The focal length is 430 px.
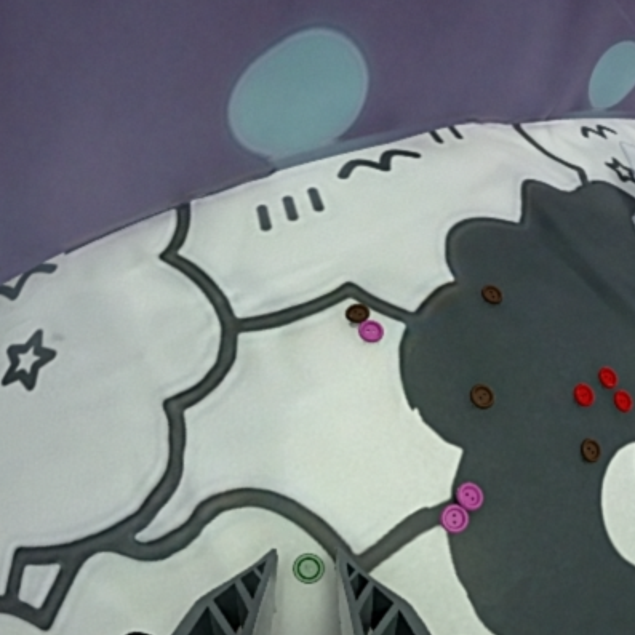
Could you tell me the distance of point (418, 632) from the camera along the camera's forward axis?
7.5cm

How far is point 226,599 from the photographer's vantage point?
93mm

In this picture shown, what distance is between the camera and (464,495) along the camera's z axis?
14.8 centimetres

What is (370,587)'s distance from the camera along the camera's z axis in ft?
0.31

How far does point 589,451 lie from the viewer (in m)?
0.16

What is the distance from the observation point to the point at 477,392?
0.17 m

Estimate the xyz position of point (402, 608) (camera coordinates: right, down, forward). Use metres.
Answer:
(0.020, 0.067, 0.084)

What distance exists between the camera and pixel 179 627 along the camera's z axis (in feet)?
0.24

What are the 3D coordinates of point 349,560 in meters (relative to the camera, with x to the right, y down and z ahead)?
(0.010, 0.071, 0.114)

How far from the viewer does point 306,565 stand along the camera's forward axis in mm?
136

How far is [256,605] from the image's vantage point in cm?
8.6
